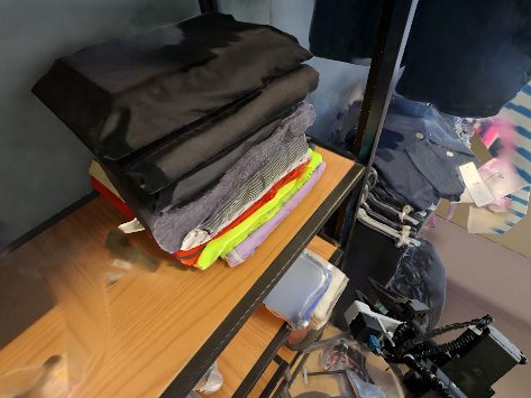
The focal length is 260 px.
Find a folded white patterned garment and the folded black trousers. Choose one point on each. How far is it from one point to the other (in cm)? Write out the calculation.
Folded white patterned garment: at (192, 239), depth ≈ 30.0 cm
Folded black trousers: at (154, 99), depth ≈ 23.3 cm
Offset in the image plane ≈ 13.5 cm
Depth offset = 30.0 − 23.3 = 6.7 cm
Distance = √(offset in the image plane² + depth offset²) = √(13.5² + 6.7²) = 15.1 cm
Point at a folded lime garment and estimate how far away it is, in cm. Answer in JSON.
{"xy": [214, 248], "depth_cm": 33.0}
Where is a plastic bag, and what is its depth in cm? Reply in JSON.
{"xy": [364, 387], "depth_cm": 109.5}
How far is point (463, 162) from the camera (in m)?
0.68
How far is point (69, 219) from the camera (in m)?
0.40
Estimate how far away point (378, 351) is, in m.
0.34
